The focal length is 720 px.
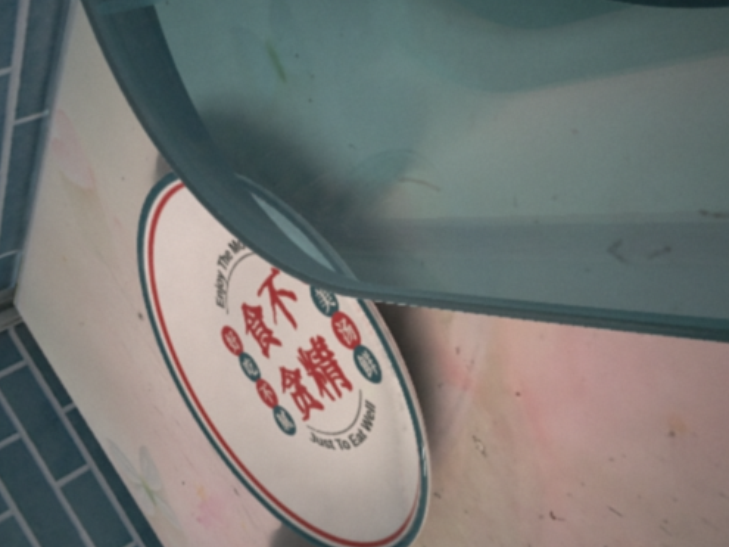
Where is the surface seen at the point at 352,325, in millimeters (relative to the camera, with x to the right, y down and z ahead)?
(-5, 21, 296)

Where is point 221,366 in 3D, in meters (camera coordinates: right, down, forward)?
(-0.079, 0.051, 0.395)

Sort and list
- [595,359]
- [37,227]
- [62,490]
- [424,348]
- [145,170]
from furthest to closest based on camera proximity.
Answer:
[62,490], [37,227], [145,170], [424,348], [595,359]

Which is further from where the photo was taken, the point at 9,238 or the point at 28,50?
the point at 9,238

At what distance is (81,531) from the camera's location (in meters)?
0.701

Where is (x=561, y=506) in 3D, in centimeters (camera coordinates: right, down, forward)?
(7.1, 8.4, 26.0)

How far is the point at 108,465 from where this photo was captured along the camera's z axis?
0.740 m

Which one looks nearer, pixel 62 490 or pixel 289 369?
pixel 289 369

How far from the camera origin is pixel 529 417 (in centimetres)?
25.4

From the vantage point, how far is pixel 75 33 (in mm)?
381

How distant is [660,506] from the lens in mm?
228

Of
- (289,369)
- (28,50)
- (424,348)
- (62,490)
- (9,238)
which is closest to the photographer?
(424,348)

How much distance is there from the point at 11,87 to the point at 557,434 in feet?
1.293

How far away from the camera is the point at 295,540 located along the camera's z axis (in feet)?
1.456

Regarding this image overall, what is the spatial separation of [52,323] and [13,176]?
5.63 inches

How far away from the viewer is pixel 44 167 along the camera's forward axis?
49.1 centimetres

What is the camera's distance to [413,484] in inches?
11.40

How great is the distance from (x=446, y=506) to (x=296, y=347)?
0.320 feet

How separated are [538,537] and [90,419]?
51.5 cm

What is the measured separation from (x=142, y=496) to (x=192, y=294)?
1.166ft

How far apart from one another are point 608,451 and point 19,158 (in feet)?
1.555

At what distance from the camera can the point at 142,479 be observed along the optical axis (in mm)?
633

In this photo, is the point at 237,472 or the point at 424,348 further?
the point at 237,472
